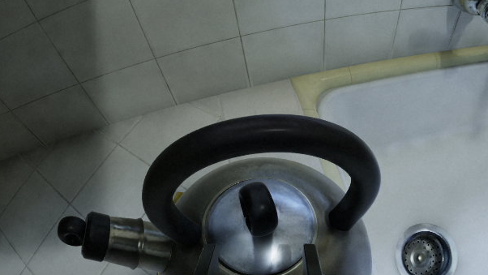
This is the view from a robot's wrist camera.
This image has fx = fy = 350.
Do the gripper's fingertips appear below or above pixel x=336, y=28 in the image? The gripper's fingertips appear below pixel x=336, y=28 in the image.
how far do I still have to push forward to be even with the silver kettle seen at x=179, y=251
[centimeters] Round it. 4 centimeters in the pointing direction.
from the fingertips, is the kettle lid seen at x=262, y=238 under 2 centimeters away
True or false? False.
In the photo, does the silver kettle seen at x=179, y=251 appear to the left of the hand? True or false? True.
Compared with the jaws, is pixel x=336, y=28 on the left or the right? Right, judging by the image.
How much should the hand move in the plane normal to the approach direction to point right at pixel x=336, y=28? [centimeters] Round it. Go 9 centimeters to the right and 14 centimeters up.
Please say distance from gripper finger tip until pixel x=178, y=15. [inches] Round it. roughly 12 inches
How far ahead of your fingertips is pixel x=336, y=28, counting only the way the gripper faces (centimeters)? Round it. Around 30 centimeters to go.
